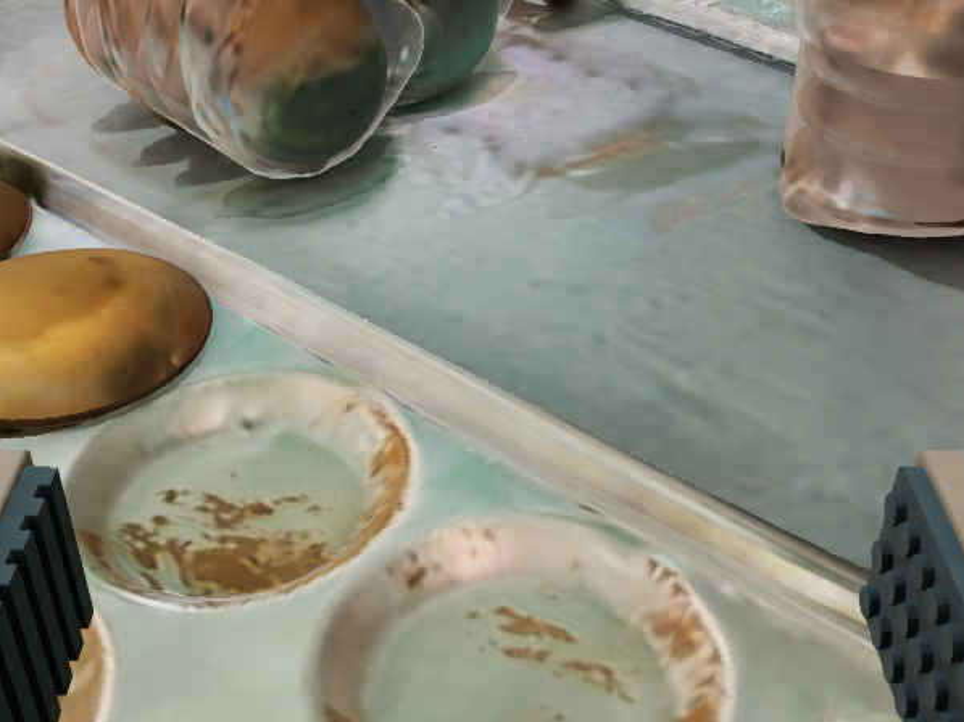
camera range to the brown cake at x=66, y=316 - 15.5 in
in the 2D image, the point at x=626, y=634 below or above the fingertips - below
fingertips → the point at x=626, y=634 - 8.1 in
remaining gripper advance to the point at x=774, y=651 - 4.1 in
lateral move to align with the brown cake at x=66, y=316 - 5.1 in left
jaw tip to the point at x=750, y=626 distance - 7.9 in
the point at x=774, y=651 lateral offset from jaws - 3.0 in right
